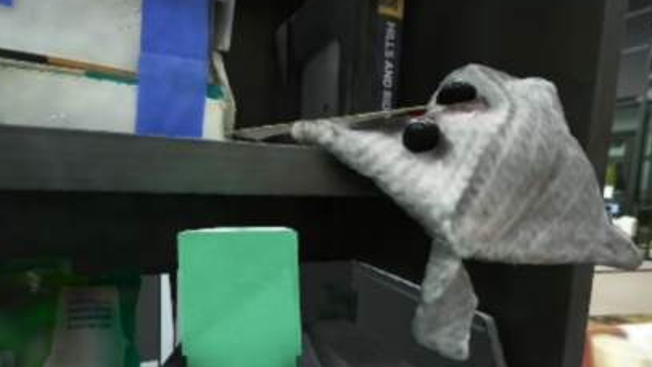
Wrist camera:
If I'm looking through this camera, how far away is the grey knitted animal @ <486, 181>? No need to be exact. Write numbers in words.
Seventeen centimetres.
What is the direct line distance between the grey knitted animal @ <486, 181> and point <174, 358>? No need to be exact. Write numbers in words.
Sixteen centimetres.
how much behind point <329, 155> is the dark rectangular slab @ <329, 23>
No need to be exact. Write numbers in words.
Twenty-four centimetres.
